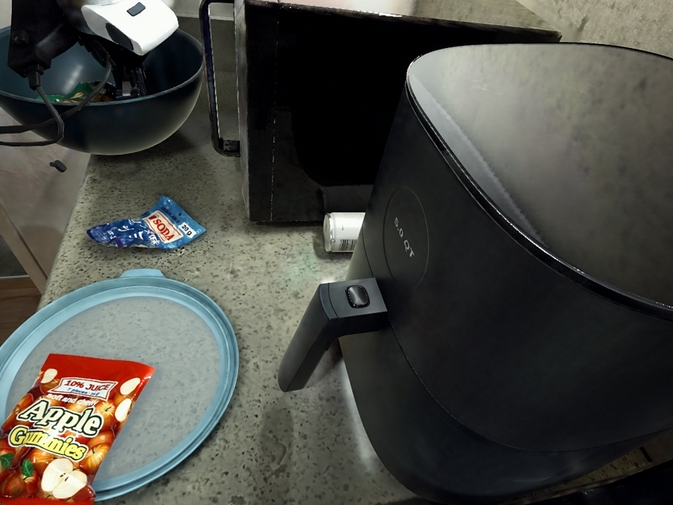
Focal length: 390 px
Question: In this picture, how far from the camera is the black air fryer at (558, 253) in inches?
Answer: 6.1 inches.

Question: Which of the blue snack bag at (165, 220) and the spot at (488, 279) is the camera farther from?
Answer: The blue snack bag at (165, 220).

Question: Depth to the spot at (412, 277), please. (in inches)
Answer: 9.7 inches.

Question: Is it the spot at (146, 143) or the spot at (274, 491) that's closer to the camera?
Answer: The spot at (274, 491).

